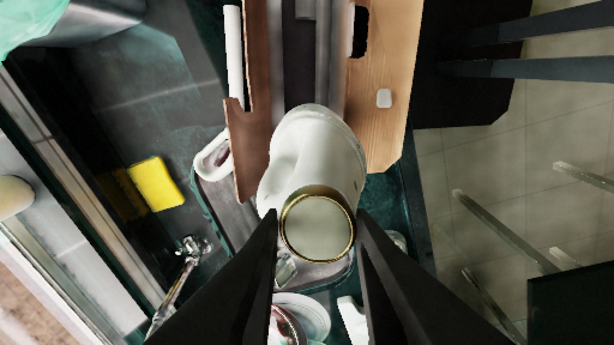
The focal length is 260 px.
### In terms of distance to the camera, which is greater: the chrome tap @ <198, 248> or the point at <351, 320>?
The point at <351, 320>, by depth.

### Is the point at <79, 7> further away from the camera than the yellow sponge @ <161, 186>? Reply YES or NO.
NO.

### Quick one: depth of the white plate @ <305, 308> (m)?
Estimated at 0.690 m.

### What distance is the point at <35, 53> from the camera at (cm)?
Looks like 43.4 cm.

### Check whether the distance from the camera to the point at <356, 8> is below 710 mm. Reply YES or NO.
YES.

